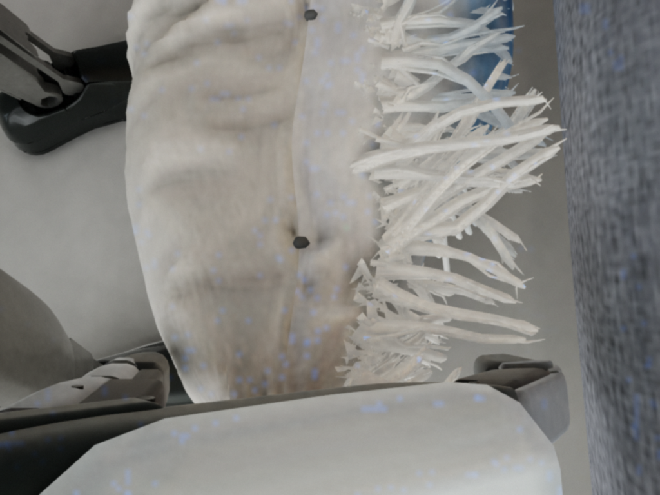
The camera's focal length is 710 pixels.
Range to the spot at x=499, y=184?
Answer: 19.0 centimeters or so.
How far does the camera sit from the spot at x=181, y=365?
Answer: Maybe 21.2 centimeters.
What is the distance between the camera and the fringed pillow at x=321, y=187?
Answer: I'd say 19.4 centimeters.
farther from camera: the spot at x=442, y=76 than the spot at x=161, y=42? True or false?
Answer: False.
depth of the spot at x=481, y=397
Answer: Maybe 11.2 centimeters.
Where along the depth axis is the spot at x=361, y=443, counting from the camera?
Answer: I'd estimate 9.3 centimeters.
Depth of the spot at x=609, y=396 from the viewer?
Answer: Looks like 18.3 centimeters.
